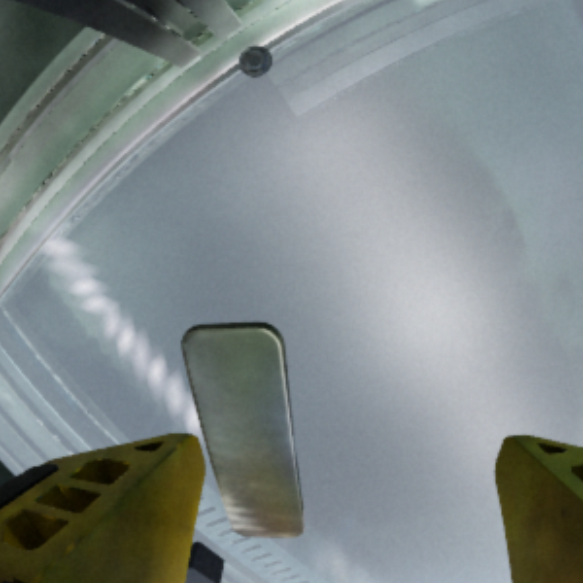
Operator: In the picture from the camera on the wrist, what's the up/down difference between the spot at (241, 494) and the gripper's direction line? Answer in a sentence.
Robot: From the hand camera's perspective, the spot at (241, 494) is offset from the gripper centerline by 95 mm down.
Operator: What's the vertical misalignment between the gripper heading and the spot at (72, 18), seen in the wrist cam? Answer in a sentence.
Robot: The TCP, moving up or down in the tool frame to center on the spot at (72, 18), needs to go 107 mm up.
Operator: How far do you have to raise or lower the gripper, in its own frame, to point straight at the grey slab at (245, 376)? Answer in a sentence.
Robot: The up/down move of the end effector in its own frame that lines it up with the grey slab at (245, 376) is 21 mm down.
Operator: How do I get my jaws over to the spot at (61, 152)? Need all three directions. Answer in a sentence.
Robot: In the end effector's own frame, reaching the spot at (61, 152) takes a move of 118 mm left, 77 mm up and 77 mm forward.
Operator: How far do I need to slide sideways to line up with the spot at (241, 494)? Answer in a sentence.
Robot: Measured sideways from the fingers, the position of the spot at (241, 494) is 53 mm left.
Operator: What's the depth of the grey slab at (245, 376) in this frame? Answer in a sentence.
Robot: The distance from the camera to the grey slab is 165 mm.
